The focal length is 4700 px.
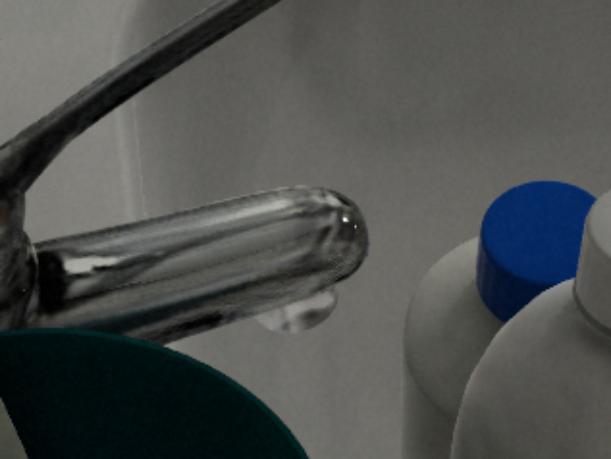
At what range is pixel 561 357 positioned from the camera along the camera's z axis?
1.091 metres

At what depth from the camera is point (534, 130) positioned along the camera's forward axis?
1373mm

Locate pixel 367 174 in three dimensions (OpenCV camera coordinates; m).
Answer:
(0.018, -0.016, 1.369)

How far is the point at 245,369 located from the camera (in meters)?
1.346

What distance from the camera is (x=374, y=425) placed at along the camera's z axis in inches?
53.25

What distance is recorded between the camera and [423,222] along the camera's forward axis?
1.370m

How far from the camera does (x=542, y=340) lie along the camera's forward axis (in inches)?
43.20

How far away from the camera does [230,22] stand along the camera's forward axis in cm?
108.3

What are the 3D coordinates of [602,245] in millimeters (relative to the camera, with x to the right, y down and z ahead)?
(68, 4, 1071)

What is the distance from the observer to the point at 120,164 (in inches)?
48.82

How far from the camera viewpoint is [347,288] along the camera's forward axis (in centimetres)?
136.5
